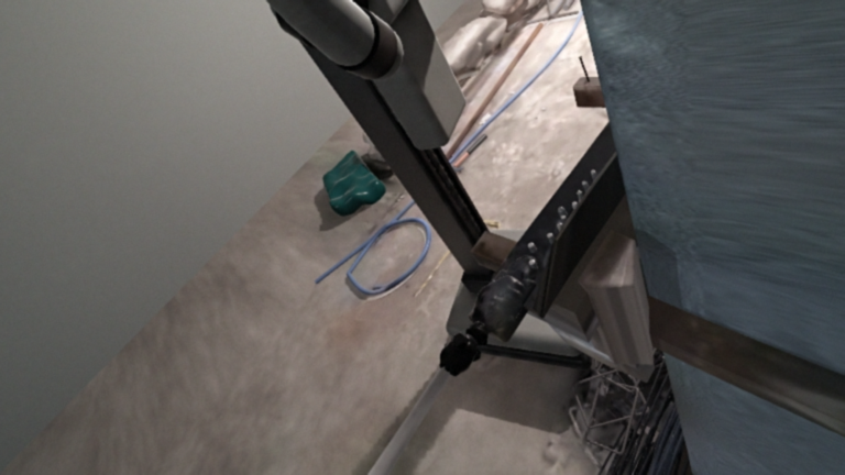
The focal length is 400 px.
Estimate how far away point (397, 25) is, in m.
0.752
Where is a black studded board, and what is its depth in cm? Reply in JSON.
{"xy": [508, 304], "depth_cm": 38.6}
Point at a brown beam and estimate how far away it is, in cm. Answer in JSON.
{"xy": [675, 327], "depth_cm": 43.7}
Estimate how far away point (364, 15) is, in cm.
54.0
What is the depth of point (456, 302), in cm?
146.5
